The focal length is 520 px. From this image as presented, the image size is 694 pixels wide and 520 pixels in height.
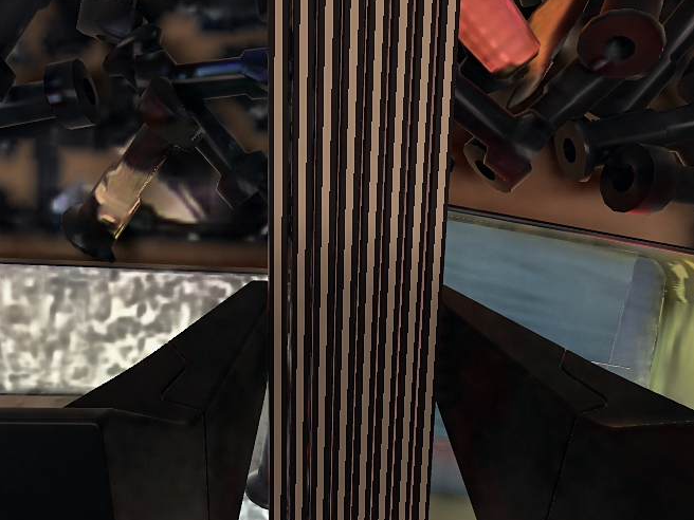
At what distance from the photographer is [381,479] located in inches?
3.96

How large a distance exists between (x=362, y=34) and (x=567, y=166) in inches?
6.22

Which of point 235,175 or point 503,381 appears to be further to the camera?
point 235,175

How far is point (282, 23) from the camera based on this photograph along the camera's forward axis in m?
0.079

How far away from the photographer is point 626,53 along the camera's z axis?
181 millimetres

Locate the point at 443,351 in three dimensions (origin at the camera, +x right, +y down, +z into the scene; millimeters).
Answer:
(17, 16, 95)

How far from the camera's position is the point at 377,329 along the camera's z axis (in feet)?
0.321

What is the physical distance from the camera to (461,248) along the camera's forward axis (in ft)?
0.590

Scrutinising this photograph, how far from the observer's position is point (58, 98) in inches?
7.06

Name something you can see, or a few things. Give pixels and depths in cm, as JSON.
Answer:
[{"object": "thin dark rod", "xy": [299, 235], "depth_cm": 8.7}, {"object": "black plastic tube", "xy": [512, 133], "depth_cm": 17.5}]

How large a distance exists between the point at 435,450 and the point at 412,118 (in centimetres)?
14.3

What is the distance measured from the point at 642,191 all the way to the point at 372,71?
0.450 feet

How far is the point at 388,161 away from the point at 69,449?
66mm

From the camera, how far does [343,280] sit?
90 millimetres

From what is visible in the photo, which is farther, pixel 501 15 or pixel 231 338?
pixel 501 15

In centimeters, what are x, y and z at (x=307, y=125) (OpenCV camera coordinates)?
(-0.7, -2.2, 8.3)

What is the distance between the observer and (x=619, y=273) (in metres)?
0.186

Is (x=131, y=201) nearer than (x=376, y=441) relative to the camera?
No
